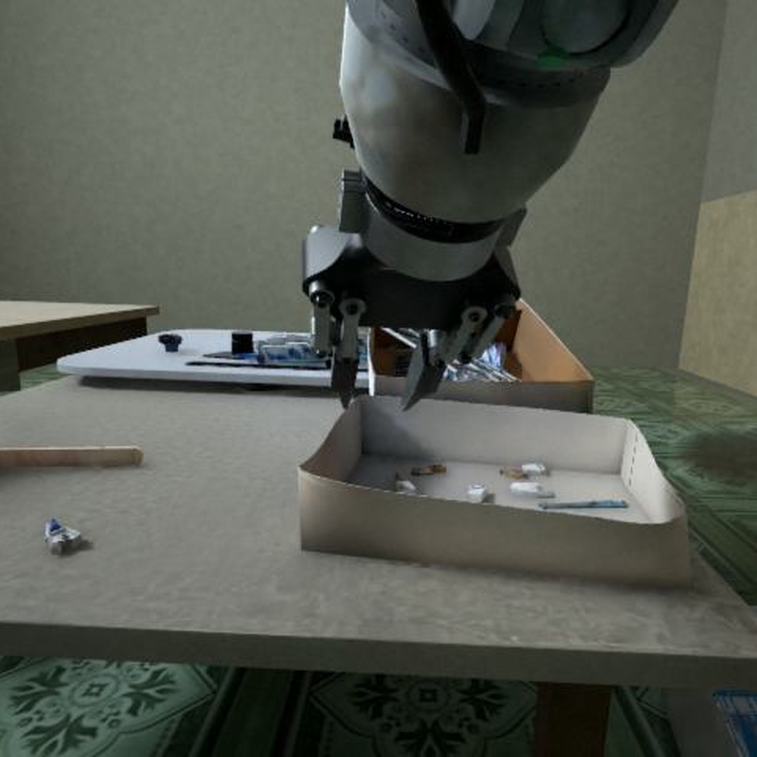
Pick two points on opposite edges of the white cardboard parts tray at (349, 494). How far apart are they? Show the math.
Actual size ~ 22.1 cm
Edge pixels: (298, 468), (684, 506)
Size in the image = sqrt((684 - 298)**2 + (506 - 468)**2) = 388 px
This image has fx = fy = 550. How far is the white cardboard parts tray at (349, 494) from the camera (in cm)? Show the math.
Depth = focal length * actual size / size in the image = 550 * 22.1 / 388 = 31.3 cm
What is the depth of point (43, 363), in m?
0.94
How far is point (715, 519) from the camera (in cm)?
95.7
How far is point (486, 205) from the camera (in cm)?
16.5
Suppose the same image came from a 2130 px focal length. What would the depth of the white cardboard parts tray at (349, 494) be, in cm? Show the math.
Depth = focal length * actual size / size in the image = 2130 * 22.1 / 388 = 121.3 cm
